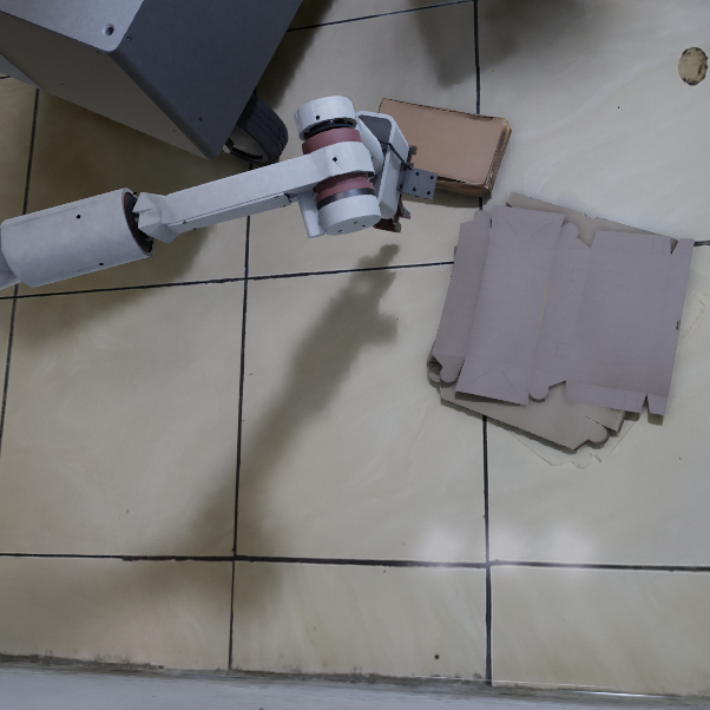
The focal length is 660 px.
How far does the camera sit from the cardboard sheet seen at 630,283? 826mm
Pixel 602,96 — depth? 914mm
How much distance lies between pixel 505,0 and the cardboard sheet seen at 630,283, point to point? 472mm
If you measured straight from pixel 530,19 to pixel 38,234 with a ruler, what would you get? 775mm
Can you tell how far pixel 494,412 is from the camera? 844mm
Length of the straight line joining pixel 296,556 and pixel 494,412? 326mm
